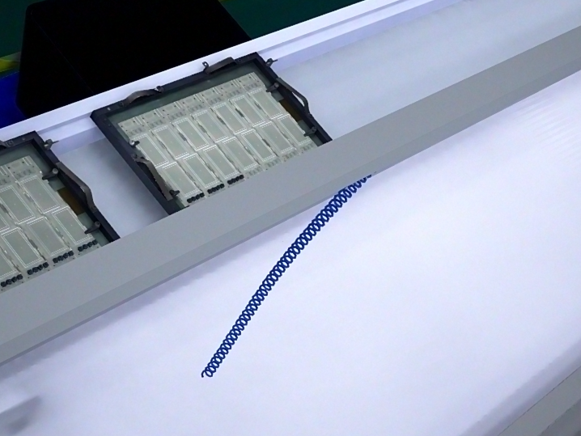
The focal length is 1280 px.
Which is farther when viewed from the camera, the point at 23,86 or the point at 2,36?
the point at 2,36

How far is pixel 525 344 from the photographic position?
2.13 metres

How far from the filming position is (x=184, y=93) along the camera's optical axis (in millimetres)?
2033

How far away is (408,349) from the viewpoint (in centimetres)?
200.2

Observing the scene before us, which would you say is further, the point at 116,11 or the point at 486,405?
the point at 116,11

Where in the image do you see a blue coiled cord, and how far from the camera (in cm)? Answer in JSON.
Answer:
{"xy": [266, 289], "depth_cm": 126.3}

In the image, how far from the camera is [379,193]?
2.19 m

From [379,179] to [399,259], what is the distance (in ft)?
0.55

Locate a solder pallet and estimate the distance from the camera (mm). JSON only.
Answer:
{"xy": [142, 170], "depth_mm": 1878}

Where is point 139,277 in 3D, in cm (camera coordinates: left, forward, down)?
(10.0, 84.9, 3.9)

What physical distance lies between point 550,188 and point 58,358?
1.10 metres

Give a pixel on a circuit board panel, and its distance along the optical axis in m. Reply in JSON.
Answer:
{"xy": [229, 171], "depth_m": 1.972}

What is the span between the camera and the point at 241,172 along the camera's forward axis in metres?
1.98

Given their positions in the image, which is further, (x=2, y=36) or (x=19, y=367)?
(x=2, y=36)

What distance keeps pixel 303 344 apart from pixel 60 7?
0.74 m

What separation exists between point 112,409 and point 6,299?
92.7cm

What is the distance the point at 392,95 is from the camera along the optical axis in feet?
7.74

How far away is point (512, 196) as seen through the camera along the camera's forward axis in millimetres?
2349

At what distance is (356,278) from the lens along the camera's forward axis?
204.2 centimetres

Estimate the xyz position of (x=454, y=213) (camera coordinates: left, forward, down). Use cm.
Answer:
(-28.7, 224.5, -0.7)
